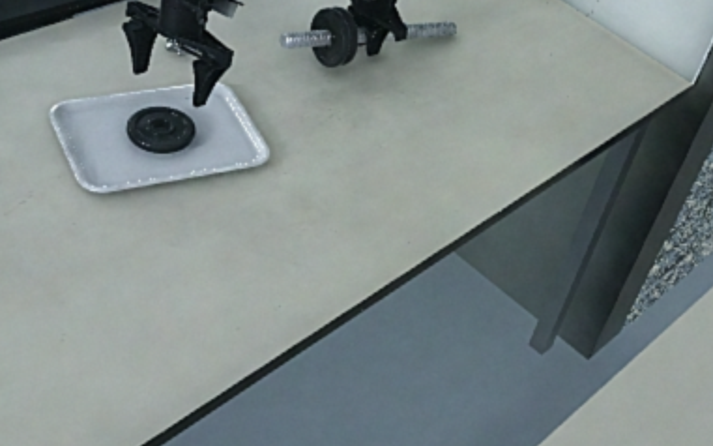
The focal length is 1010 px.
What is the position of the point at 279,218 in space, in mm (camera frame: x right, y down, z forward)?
(-102, -6, 1375)

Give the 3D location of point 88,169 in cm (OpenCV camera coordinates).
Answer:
(-35.2, -7.0, 138.1)

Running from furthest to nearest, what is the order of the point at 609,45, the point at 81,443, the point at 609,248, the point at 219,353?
the point at 609,248, the point at 609,45, the point at 219,353, the point at 81,443

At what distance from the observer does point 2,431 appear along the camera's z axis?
3.525 feet

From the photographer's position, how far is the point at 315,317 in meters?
1.253

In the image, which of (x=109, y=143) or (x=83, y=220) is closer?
(x=83, y=220)

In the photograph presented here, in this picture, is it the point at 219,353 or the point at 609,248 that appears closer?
the point at 219,353

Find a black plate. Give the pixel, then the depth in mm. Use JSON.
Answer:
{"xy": [178, 137], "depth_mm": 1435}

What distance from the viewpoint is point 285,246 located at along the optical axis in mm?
1337

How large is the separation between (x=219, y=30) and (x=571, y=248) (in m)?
0.861

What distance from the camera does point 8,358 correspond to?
45.00 inches

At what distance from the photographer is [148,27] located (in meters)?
1.404

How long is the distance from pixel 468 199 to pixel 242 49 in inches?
18.13

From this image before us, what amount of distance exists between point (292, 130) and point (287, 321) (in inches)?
14.91

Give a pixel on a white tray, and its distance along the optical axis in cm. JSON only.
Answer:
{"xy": [87, 130], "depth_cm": 143.9}

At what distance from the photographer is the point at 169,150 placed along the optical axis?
142.3cm

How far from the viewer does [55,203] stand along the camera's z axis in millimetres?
1331

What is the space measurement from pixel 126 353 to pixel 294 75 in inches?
24.08

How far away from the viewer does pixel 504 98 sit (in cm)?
167.3
